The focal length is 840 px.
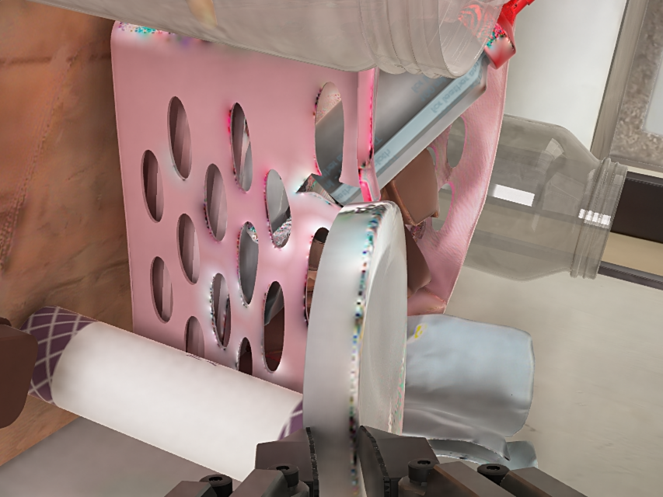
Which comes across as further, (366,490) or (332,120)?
(332,120)

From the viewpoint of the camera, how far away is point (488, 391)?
0.515m

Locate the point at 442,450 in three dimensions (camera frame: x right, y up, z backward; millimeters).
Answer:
(59, -107, -445)

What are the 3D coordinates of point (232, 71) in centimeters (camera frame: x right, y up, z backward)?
(-4.3, 7.7, -36.5)

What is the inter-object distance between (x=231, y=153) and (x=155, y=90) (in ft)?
0.155

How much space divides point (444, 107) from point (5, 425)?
0.865ft

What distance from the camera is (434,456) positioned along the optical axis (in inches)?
7.18

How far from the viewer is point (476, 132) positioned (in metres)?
0.673

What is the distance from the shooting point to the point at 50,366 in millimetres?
398

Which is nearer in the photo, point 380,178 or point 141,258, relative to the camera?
point 141,258

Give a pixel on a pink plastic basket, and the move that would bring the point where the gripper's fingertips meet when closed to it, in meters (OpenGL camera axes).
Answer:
[282, 84], offset (-0.021, 0.121, -0.126)

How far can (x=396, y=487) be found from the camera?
0.170m

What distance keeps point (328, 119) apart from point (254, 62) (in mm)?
104

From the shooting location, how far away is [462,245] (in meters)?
0.711

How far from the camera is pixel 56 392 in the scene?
399 mm

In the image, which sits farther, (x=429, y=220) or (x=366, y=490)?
(x=429, y=220)

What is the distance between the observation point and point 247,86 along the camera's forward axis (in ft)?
1.195

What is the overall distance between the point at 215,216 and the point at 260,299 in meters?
0.048
